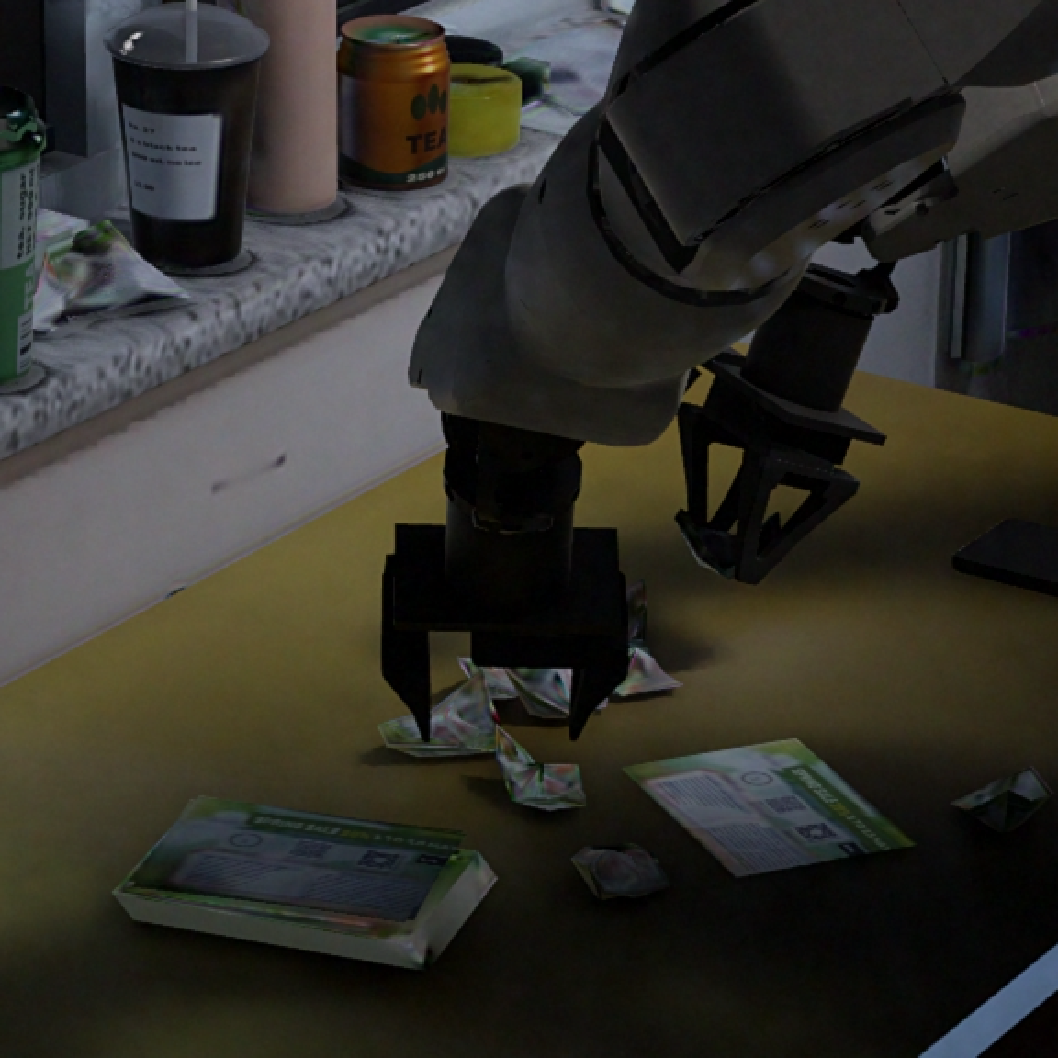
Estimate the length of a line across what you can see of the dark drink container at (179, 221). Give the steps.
True size ≈ 6.8 cm
Edges: (124, 162), (249, 163)
Size in pixels = √((249 - 124)² + (163 - 162)²) = 125 px
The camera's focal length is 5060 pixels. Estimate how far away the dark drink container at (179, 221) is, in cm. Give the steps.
Depth = focal length · true size / size in pixels = 5060 · 6.8 / 125 = 275.3 cm
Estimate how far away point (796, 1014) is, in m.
2.37
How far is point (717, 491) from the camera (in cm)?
297.3
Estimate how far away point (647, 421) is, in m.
2.08
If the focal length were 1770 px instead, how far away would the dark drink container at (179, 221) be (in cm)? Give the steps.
Depth = focal length · true size / size in pixels = 1770 · 6.8 / 125 = 96.3 cm
